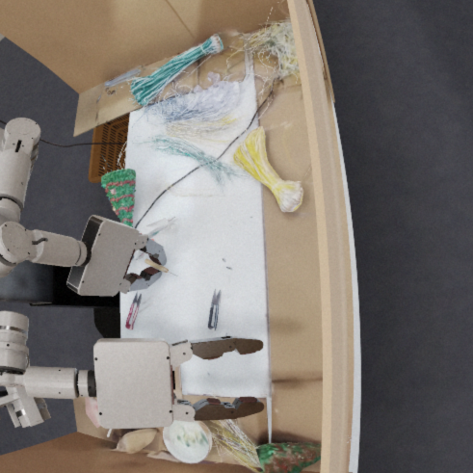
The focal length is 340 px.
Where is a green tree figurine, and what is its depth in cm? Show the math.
Pixel: (121, 196)
Edge pixels: (118, 168), (118, 216)
Apparent span = 216 − 168 = 48 px
Real span ≈ 12.9 cm
Depth = focal length × real span ÷ apparent span = 340 × 12.9 ÷ 48 = 91.4 cm
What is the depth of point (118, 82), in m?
1.051
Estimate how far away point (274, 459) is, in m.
0.594
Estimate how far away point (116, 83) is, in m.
1.054
